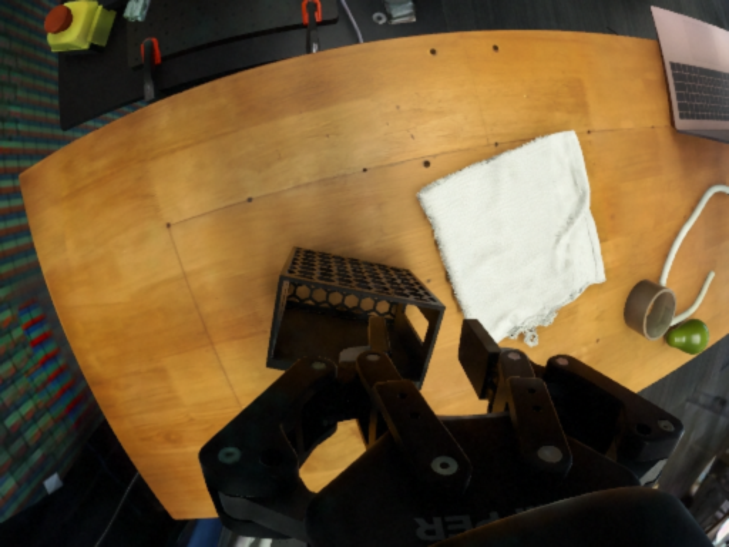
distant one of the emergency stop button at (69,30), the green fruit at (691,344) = the green fruit
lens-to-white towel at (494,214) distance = 40 centimeters
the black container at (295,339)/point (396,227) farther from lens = point (396,227)
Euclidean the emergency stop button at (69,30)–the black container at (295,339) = 53 centimeters
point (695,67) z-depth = 38 centimeters
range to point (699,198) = 45 centimeters
